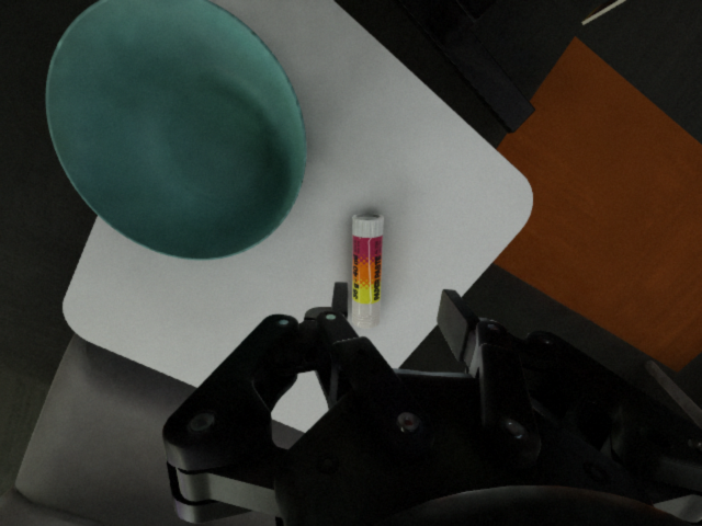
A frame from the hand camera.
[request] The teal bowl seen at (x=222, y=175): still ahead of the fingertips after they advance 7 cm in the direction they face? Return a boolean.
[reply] true
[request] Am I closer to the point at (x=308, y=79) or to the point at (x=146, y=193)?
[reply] the point at (x=308, y=79)
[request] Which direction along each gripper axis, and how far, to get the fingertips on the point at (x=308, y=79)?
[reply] 6 cm left / 14 cm up / 14 cm forward
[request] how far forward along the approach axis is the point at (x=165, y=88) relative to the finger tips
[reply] around 12 cm
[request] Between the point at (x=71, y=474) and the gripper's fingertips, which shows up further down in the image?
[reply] the point at (x=71, y=474)
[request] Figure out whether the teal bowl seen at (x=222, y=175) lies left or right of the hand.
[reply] left
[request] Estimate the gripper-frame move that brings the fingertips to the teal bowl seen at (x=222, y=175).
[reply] 14 cm left / 6 cm up / 13 cm forward
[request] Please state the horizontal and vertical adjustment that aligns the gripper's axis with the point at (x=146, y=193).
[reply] 20 cm left / 5 cm up
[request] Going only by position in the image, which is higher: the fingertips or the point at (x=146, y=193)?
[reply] the point at (x=146, y=193)
